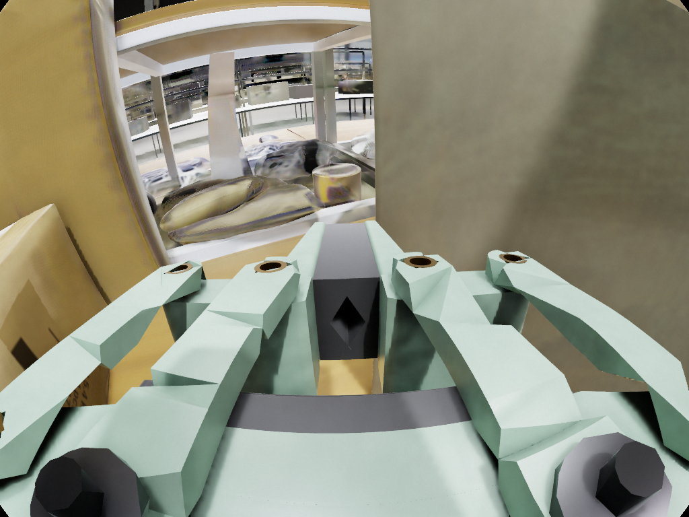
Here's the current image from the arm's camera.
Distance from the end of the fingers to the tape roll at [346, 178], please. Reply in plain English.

Measured at the fingertips, my distance to the tape roll is 36.8 cm.

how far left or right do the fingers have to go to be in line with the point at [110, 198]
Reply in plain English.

The left/right gap between the gripper fingers and the point at [110, 198] measures 23.9 cm left.

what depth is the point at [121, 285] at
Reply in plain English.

Measured from the camera, the point at [121, 285] is 28.7 cm away.

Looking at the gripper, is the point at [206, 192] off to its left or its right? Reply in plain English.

For alignment with the point at [206, 192], the direction of travel is left.

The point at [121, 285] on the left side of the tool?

yes

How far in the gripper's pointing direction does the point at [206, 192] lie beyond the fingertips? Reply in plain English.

Along the tool axis, the point at [206, 192] sits beyond the tool tip by 35.4 cm.

